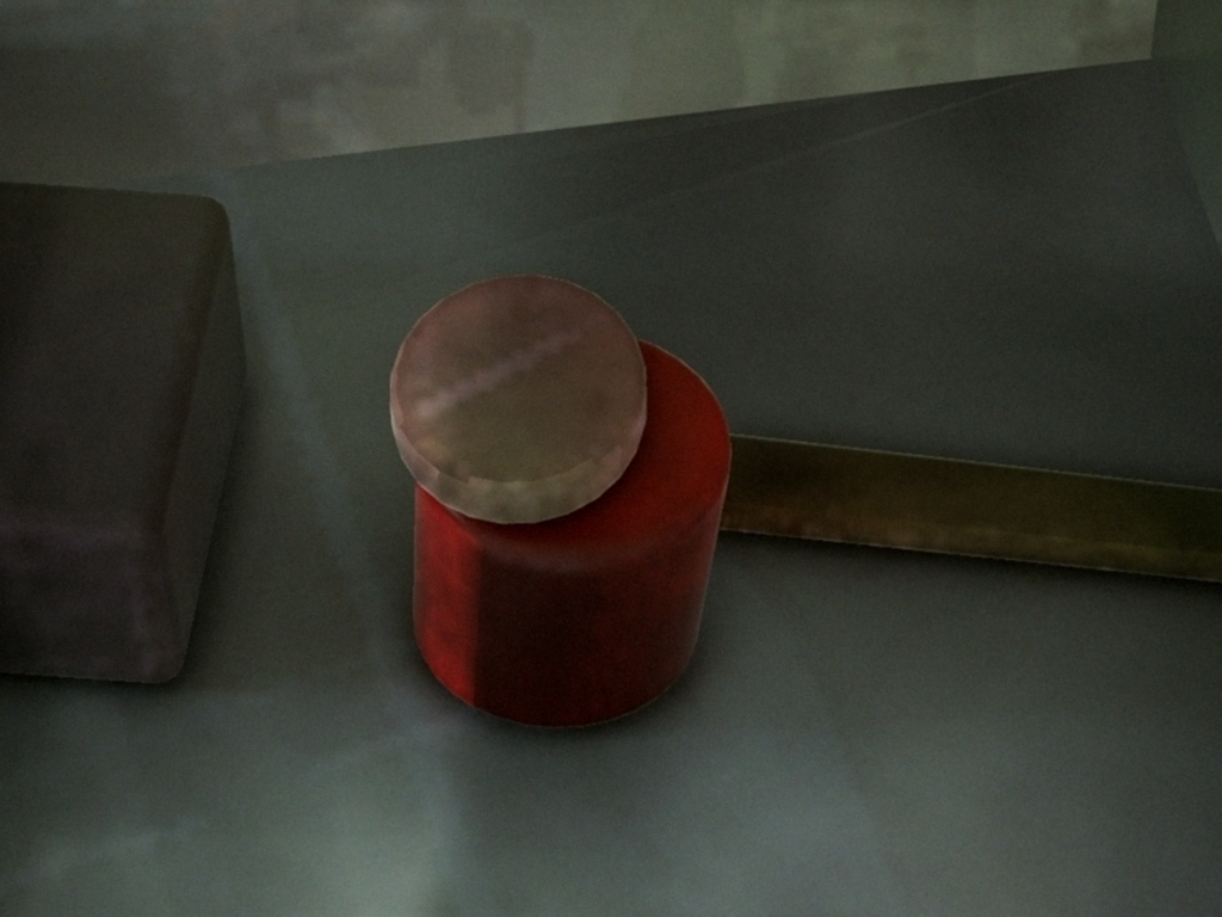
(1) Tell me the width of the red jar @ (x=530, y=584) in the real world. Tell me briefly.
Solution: Best guess: 69 mm.
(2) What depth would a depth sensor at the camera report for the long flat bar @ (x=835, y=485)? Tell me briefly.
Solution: Looks like 885 mm.
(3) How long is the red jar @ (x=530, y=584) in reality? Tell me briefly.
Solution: 102 mm.
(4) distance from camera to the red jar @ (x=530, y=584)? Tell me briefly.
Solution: Close to 816 mm.
